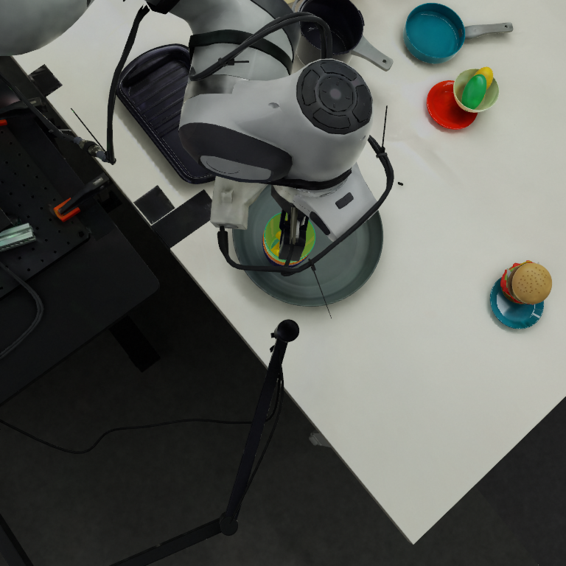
What's the distance from my viewpoint to the small blue plate at pixel (x=532, y=312)?
(A) 192.2 centimeters (B) 109.4 centimeters
B
Distance from the small blue plate at pixel (x=532, y=312) to the green oval toy at pixel (x=480, y=77)?
(A) 41.4 centimeters (B) 25.8 centimeters (C) 106.6 centimeters (D) 66.5 centimeters
A
So how far away from us is the small blue pan at pixel (x=434, y=42) in this picture?
(A) 119.1 centimeters (B) 213.7 centimeters
A
Find the depth of the spot at pixel (x=385, y=15).
(A) 62.8 centimeters (B) 432.4 centimeters (C) 119.5 centimeters (D) 227.3 centimeters
C
What's farther from the viewpoint: the toy hamburger at pixel (x=525, y=276) or the spot at pixel (x=156, y=382)?
(A) the spot at pixel (x=156, y=382) (B) the toy hamburger at pixel (x=525, y=276)
A
Estimate the camera's range to the green oval toy at pixel (x=480, y=77).
(A) 532.1 centimeters (B) 110.5 centimeters (C) 242.4 centimeters
B
What depth would a depth sensor at the camera report for the spot at pixel (x=438, y=187)?
(A) 174.1 centimeters (B) 113.1 centimeters
B
Is the separation between the spot at pixel (x=57, y=152) and the camera under 70 centimeters?
(A) Yes (B) No
B
